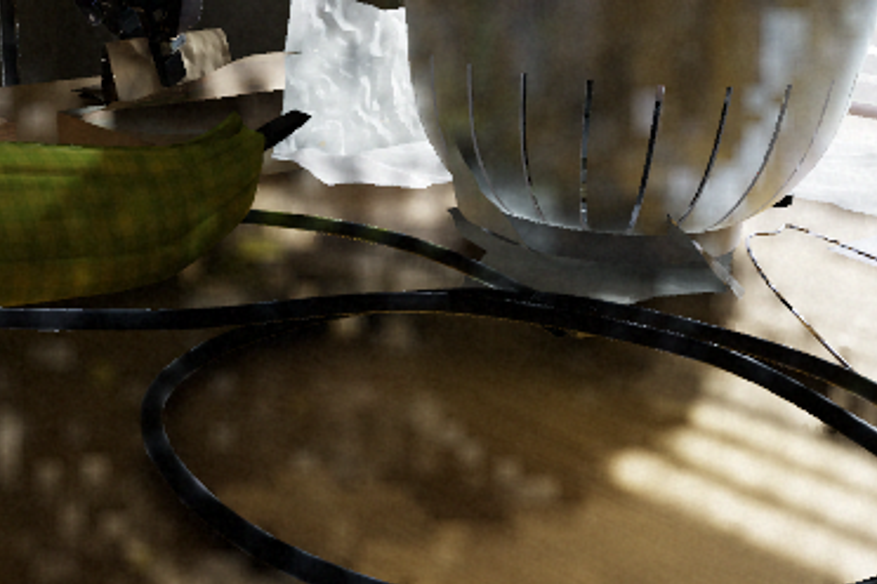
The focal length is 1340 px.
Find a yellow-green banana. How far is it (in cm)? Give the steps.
Pixel: (78, 201)
Edges: (42, 141), (44, 300)
Size in the image = √((44 − 42)² + (300 − 141)²) = 159 px
True size ≈ 6.8 cm
Distance = focal length × true size ÷ size in the image = 1340 × 6.8 ÷ 159 = 57.3 cm
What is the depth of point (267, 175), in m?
0.772
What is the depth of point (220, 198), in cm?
59.8
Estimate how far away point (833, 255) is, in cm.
65.9
